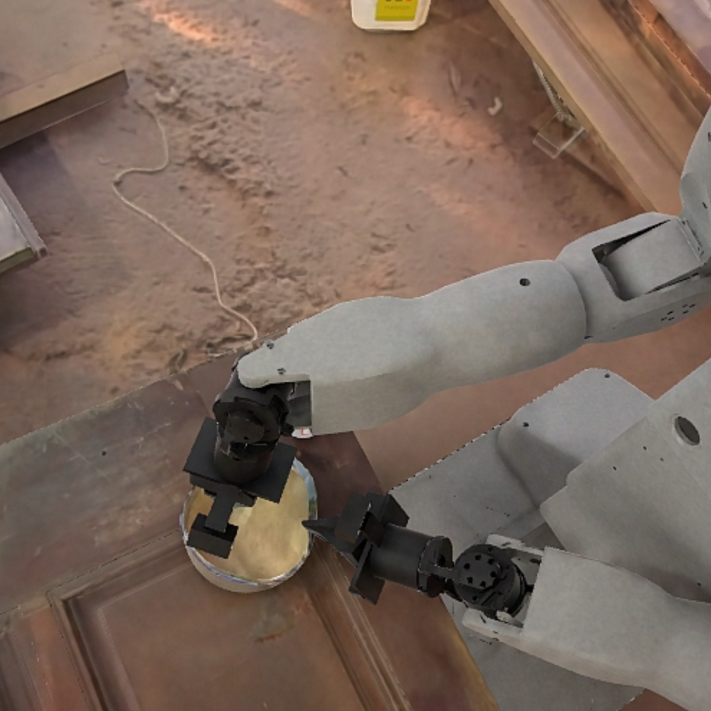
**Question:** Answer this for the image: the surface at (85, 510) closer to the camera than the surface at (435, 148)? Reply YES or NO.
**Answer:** YES.

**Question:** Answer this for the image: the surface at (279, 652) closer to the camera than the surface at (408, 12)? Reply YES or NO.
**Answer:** YES.

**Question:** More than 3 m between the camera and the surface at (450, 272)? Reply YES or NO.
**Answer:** NO.

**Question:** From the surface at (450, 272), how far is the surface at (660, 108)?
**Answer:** 0.64 m.

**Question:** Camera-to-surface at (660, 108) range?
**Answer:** 2.08 m.

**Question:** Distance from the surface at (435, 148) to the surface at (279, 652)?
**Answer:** 1.45 m.

